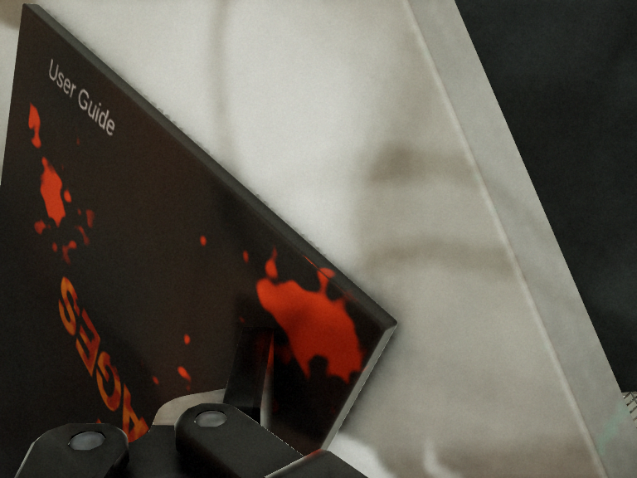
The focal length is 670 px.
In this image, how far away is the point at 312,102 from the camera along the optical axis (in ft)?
0.45

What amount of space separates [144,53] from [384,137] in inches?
3.09

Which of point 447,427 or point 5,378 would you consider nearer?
point 447,427

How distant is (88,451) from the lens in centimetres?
9.9

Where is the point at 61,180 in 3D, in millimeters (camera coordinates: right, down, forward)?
(-77, -18, 202)

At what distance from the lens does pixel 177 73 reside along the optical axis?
165 millimetres

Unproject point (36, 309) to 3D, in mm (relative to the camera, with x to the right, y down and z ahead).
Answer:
(-97, 24, 230)

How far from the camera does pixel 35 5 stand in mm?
200

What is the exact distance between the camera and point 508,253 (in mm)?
115

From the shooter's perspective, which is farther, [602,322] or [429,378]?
[602,322]

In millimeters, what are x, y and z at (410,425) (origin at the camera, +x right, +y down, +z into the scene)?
(19, 38, 136)

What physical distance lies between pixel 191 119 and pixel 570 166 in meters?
0.12

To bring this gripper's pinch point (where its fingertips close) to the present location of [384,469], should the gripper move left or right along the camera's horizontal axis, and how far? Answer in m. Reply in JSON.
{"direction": "left", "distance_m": 0.018}

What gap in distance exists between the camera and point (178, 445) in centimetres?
10.5

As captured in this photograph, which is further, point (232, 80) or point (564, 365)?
point (232, 80)

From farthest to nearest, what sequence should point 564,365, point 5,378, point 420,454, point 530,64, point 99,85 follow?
point 5,378 → point 530,64 → point 99,85 → point 420,454 → point 564,365

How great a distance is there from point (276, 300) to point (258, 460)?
5.4cm

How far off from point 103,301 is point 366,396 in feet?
0.31

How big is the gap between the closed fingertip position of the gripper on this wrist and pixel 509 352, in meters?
0.05

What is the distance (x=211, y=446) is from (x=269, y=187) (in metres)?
0.07

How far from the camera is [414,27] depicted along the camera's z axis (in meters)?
0.12

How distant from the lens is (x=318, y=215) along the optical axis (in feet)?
0.47

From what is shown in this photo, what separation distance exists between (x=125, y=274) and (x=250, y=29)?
0.262 ft

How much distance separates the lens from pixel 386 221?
0.430ft

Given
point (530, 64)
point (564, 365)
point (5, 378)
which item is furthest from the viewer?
point (5, 378)

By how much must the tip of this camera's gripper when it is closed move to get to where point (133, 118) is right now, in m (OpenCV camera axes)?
(-0.079, -0.058, 0.004)

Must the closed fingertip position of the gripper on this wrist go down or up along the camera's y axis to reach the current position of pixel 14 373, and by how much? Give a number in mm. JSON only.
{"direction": "down", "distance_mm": 24}
